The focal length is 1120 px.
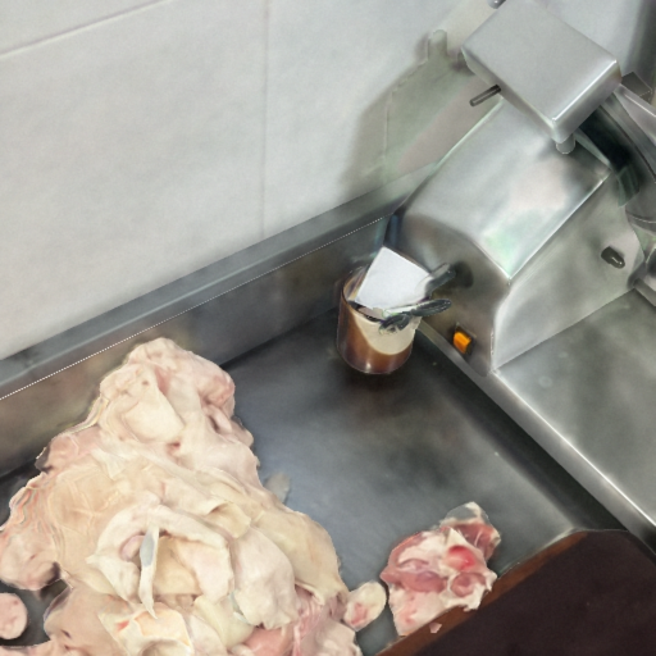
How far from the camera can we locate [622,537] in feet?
3.205

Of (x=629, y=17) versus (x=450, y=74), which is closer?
(x=450, y=74)

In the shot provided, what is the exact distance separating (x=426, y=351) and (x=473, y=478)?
0.160 metres

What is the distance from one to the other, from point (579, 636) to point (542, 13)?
506mm

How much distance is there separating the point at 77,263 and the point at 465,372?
0.397 metres

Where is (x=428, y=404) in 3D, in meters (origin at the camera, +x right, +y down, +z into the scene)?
(0.100, 0.075, 1.104)

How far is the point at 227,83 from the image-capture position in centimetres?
91.9

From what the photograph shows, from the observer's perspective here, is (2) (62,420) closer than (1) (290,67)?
No

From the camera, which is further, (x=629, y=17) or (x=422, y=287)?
(x=629, y=17)

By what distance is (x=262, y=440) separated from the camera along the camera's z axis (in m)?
1.062

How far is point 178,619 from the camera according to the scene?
803 mm

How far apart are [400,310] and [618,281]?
239mm

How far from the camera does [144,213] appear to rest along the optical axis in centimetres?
95.7

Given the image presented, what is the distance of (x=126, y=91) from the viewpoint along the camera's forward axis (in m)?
0.859

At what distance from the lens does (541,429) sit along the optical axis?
104.4 centimetres

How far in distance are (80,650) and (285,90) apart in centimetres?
49.5

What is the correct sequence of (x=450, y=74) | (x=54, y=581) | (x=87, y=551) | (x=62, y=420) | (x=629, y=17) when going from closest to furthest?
(x=87, y=551), (x=54, y=581), (x=62, y=420), (x=450, y=74), (x=629, y=17)

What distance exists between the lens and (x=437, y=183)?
1.061 metres

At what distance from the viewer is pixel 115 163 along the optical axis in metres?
0.900

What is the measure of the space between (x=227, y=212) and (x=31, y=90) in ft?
0.851

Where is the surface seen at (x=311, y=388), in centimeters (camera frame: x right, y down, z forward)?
(-1.6, 6.0, 110.8)

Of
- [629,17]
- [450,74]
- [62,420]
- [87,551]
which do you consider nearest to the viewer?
[87,551]

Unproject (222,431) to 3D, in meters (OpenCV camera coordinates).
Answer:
(-0.096, 0.093, 1.008)
